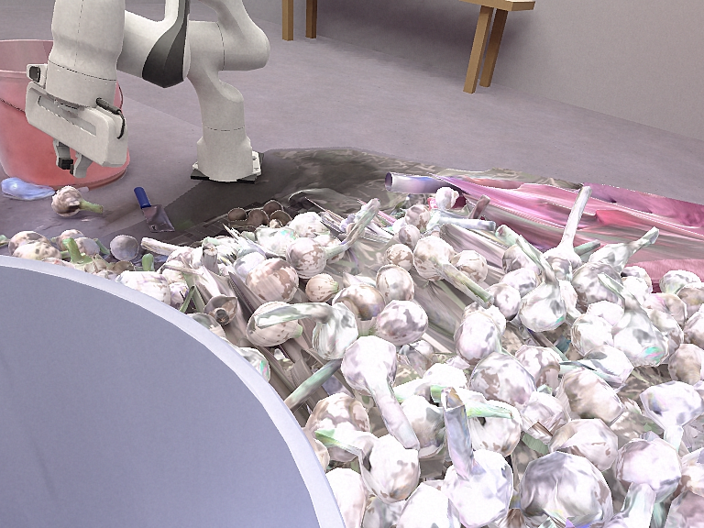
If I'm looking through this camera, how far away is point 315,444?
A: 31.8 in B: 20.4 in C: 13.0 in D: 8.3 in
C
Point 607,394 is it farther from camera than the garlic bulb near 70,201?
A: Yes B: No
B
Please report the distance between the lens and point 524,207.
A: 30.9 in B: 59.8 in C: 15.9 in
A
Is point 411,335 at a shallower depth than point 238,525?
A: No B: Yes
A
